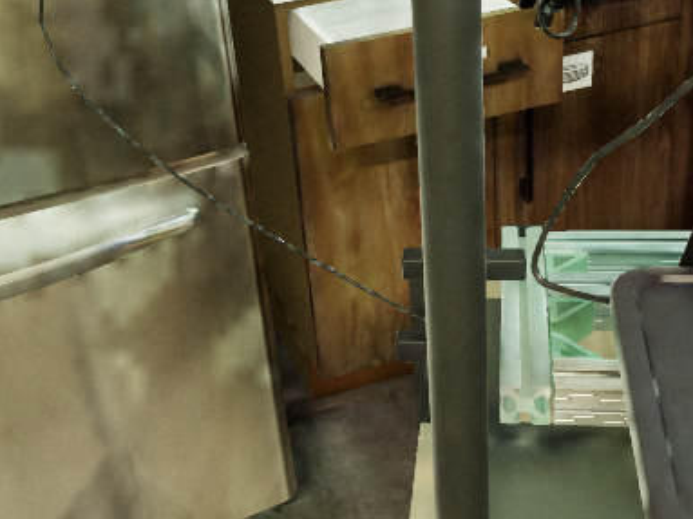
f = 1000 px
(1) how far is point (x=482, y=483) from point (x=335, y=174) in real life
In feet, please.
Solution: about 3.6 ft
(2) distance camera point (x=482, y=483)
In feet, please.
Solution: about 2.0 ft
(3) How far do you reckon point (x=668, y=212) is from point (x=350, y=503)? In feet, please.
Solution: about 2.7 ft
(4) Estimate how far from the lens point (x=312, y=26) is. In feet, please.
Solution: about 4.8 ft
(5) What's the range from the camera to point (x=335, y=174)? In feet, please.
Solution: about 5.5 ft
